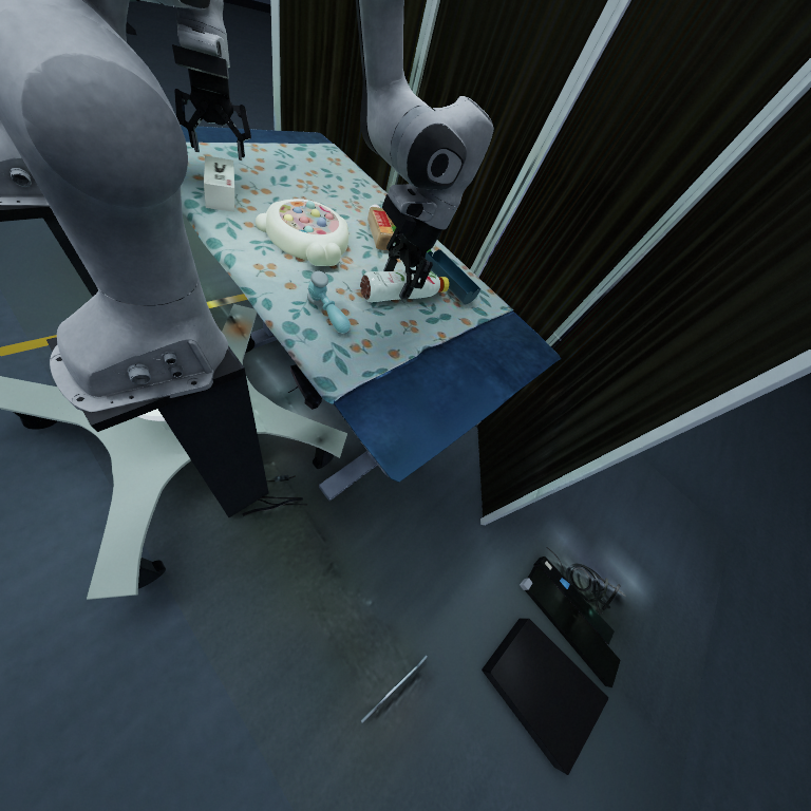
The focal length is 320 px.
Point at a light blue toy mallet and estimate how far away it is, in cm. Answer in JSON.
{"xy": [319, 288], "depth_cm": 64.3}
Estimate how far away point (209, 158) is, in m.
0.766
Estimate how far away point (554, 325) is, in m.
1.105
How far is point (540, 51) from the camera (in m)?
0.940
